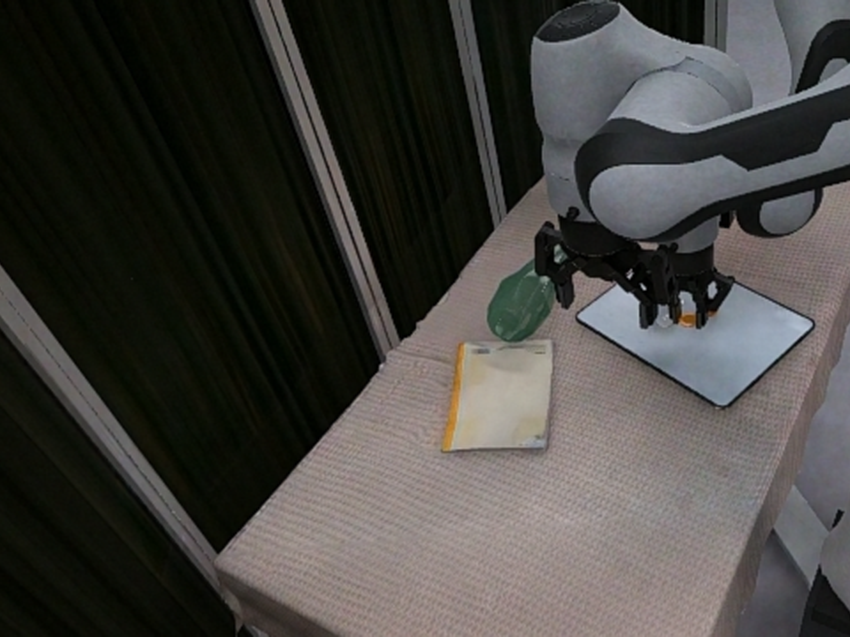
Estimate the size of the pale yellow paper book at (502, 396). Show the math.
Physical size ≈ 15.4 cm
Opposite edges: (451, 396), (552, 396)
Size in pixels = 552 - 451 = 101 px
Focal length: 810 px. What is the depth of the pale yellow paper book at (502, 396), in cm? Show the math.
Distance from the camera = focal length · physical size / size in pixels = 810 · 15.4 / 101 = 123.5 cm
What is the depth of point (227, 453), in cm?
131.1
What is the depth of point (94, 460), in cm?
104.0
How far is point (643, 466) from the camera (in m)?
1.102
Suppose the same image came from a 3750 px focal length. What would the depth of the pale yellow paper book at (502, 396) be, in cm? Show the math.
Distance from the camera = focal length · physical size / size in pixels = 3750 · 15.4 / 101 = 571.8 cm
